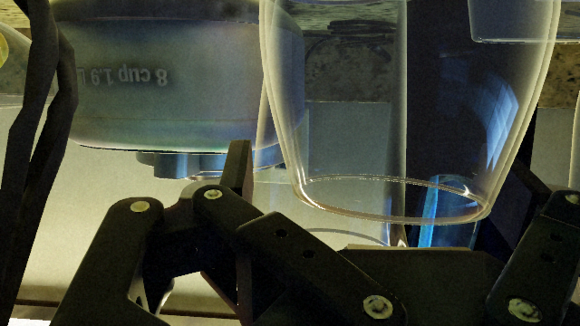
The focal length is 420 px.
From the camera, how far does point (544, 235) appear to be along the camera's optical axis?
3.65 inches

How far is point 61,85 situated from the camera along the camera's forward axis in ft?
0.20

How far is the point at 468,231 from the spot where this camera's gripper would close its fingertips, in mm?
282

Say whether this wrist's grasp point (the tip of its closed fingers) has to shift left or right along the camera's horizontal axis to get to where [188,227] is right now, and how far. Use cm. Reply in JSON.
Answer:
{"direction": "left", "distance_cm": 5.6}

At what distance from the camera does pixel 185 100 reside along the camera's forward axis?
29.9 cm

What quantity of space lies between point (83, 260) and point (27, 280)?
2.667 ft

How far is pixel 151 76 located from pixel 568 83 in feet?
1.85

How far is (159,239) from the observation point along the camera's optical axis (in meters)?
0.11

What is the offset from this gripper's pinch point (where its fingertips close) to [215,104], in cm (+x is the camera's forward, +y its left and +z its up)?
(12.9, 8.3, 3.7)

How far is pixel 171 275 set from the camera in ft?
0.37

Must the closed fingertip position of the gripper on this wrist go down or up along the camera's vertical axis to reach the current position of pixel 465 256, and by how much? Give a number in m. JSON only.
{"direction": "down", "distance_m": 0.027}

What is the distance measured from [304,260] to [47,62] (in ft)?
0.18

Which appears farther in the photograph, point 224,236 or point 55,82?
point 55,82

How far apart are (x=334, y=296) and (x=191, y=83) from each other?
9.74 inches

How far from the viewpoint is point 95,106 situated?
309 mm

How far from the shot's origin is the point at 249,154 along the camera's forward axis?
150 millimetres

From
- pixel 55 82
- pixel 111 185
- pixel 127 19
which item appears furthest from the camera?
pixel 111 185

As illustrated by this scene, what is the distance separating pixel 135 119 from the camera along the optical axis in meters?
0.30

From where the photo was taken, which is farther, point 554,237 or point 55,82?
point 55,82

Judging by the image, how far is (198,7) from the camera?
0.28m

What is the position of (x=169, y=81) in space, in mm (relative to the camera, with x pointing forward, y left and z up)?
(297, 85, 58)

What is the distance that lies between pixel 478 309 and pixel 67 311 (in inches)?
3.08

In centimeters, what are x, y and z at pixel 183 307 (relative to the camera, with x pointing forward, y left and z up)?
(73.3, 18.7, -25.4)

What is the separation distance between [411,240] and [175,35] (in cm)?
28.2

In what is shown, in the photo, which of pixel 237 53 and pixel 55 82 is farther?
pixel 55 82

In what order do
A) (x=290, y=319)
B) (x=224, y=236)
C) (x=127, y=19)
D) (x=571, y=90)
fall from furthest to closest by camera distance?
(x=571, y=90) > (x=127, y=19) > (x=224, y=236) > (x=290, y=319)

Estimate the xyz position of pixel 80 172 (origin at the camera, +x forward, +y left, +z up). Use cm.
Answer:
(70.2, 35.2, -1.6)
